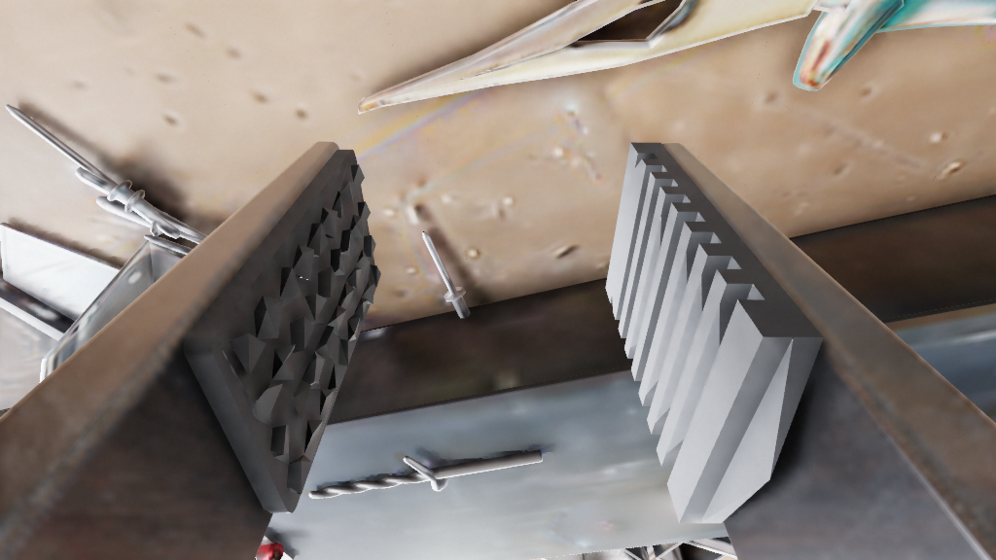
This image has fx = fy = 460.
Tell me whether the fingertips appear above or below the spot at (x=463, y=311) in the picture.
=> Above
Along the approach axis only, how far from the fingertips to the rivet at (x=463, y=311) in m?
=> ~0.070 metres
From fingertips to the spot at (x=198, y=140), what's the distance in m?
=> ~0.118 metres
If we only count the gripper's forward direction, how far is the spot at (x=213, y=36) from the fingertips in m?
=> ~0.076 metres
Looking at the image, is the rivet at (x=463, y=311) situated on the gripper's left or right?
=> Left
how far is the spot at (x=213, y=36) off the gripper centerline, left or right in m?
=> 0.075 metres left
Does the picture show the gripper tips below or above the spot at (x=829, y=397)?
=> Above
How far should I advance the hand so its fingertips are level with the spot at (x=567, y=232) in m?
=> ~0.076 metres
